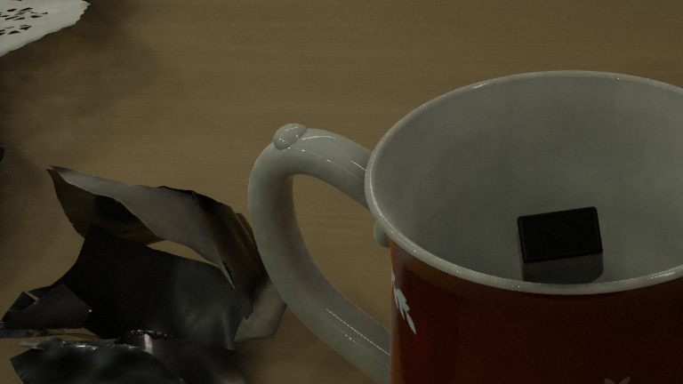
The distance separating pixel (437,193) and the grey crumpled wrapper @ (142,313) is roughly 107 millimeters.
The grey crumpled wrapper @ (142,313) lies at roughly 680 millimeters from the camera.
Checking pixel (132,160) against pixel (437,193), the one with less depth is pixel (437,193).
Between pixel (352,318) and pixel (481,292), the greater distance from the camera belongs to pixel (352,318).
Between pixel (188,59) and pixel (384,90), the distance is 67 millimeters.
Of pixel (377,305) and pixel (188,59), the one in front from the camera's view is pixel (377,305).
The range from the camera to pixel (384,90) is 794 millimeters.
